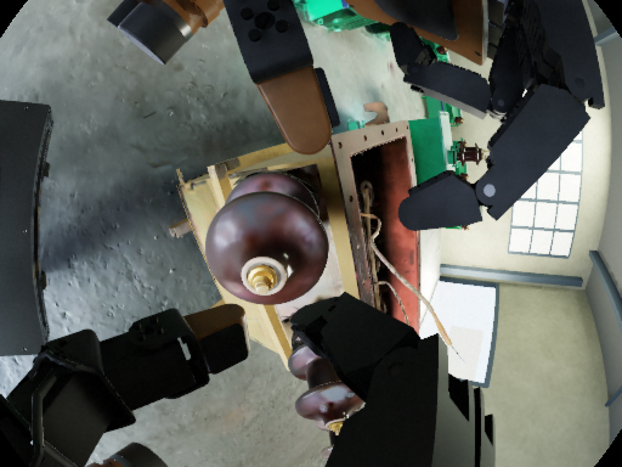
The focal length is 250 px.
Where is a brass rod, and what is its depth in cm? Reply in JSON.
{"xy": [261, 275], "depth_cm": 21.4}
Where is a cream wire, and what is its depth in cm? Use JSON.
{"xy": [417, 292], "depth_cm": 25.5}
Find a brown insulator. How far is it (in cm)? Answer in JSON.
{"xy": [236, 240], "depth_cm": 23.8}
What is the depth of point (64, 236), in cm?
57.6
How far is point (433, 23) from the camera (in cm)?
10.6
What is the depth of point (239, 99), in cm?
112.6
